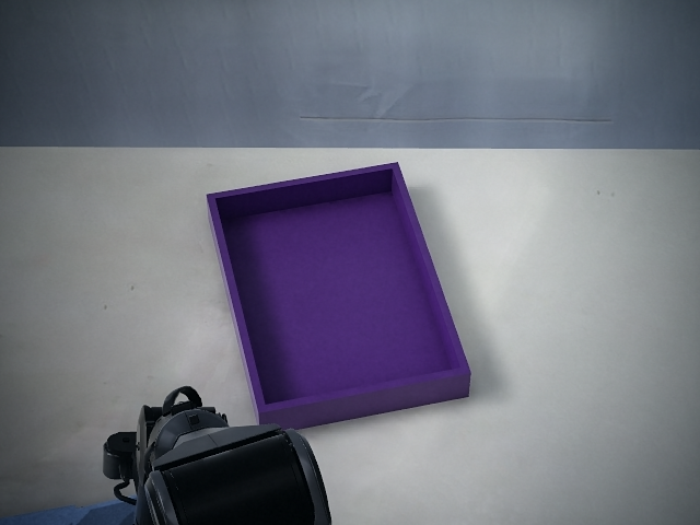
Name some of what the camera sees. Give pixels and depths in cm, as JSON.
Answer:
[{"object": "box", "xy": [313, 288], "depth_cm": 163.6}]

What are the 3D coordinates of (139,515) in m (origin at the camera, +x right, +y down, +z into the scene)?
(-0.161, 0.193, 1.251)

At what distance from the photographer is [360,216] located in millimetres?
1698

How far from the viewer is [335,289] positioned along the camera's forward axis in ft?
5.364

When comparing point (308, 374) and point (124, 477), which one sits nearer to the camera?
point (124, 477)

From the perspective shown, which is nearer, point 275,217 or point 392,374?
point 392,374

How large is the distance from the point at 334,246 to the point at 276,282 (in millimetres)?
75

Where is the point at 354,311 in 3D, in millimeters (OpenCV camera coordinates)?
(5, 48, 1617)

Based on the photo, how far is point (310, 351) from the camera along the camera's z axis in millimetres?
1585

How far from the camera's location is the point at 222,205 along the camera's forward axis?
5.500ft

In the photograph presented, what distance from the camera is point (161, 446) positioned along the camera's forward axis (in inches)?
43.53

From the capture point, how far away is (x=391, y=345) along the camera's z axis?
62.61 inches

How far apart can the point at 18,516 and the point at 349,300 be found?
391mm

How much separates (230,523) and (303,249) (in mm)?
756

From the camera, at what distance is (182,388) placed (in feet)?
3.774

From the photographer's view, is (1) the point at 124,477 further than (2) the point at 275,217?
No

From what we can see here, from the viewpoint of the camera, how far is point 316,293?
1631 millimetres

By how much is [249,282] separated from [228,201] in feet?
0.303
